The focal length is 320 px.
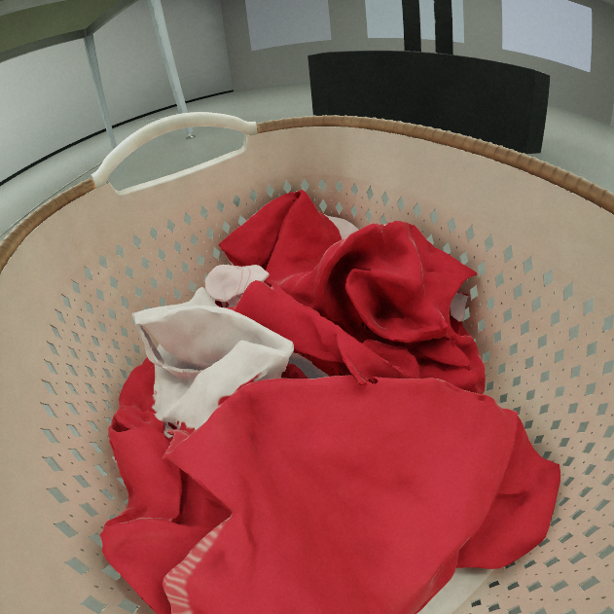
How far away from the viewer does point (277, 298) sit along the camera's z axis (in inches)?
5.84

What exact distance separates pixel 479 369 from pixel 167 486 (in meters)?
0.15

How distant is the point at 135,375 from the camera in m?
0.18

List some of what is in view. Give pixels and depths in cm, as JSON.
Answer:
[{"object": "laundry basket", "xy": [376, 158], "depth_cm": 18.5}]

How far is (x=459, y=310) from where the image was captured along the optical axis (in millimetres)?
176

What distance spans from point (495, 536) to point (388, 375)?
9.6cm

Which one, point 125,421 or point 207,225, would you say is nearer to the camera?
point 125,421

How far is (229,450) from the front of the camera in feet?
0.27

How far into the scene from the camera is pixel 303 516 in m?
0.08

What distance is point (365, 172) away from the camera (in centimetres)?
19.7

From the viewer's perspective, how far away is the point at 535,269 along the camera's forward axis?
128 mm

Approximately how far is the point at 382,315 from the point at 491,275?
67mm

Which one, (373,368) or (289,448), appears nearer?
(289,448)

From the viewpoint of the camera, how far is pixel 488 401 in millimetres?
128

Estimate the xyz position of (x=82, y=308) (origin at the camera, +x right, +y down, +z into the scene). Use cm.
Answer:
(-13.3, 0.1, 15.8)

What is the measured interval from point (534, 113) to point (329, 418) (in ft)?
2.64

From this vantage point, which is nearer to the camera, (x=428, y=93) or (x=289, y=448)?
(x=289, y=448)

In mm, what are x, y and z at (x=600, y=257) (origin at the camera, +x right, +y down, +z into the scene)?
(125, -21, 95)
